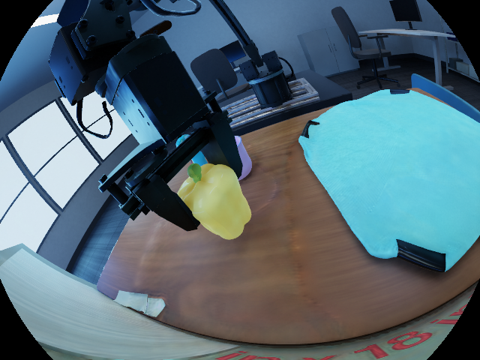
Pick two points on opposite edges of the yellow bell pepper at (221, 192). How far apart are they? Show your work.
Real size ≈ 3.9 cm
Edges: (196, 218), (237, 177)
Size in pixels = √((237 - 196)² + (218 - 177)²) = 58 px
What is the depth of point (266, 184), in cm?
21.5
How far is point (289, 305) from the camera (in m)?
0.104
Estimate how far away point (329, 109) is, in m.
0.273
